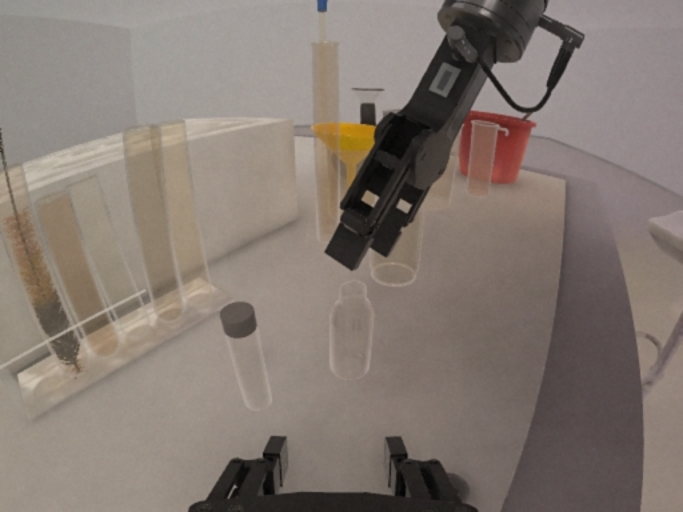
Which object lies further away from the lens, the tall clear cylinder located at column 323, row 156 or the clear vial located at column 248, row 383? The tall clear cylinder.
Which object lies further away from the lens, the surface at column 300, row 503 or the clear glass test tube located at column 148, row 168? The clear glass test tube located at column 148, row 168.
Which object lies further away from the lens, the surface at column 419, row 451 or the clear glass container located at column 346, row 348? The clear glass container located at column 346, row 348.
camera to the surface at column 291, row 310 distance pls 13.0 in.
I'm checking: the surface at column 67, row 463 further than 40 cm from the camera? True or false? False.
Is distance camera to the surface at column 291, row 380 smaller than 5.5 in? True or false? False.
